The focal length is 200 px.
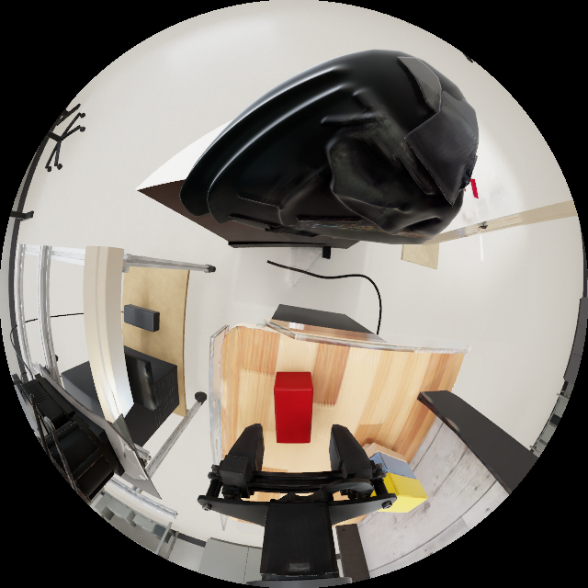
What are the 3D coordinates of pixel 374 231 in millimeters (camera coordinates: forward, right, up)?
(304, 132, 103)

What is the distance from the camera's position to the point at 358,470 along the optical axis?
7.3 centimetres

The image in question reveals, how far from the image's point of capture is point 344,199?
0.170 m

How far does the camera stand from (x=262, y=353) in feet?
0.540

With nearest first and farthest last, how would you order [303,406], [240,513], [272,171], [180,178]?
[240,513] < [303,406] < [272,171] < [180,178]

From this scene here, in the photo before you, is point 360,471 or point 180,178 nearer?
point 360,471

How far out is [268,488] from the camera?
75 millimetres

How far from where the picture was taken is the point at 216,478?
0.239 feet

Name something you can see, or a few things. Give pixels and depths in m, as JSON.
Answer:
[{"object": "red block", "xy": [294, 419], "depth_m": 0.138}]

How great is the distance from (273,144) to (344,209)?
0.360ft

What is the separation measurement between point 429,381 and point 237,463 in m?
0.196

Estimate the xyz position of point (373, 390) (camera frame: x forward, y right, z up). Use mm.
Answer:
(168, 76, -92)

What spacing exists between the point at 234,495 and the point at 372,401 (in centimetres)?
15.0

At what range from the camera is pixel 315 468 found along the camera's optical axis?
0.176m

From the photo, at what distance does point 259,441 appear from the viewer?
0.335ft

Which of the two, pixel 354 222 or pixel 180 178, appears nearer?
pixel 180 178

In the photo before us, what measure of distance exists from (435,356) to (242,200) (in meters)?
0.266

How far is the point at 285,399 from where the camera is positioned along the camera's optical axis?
5.36 inches
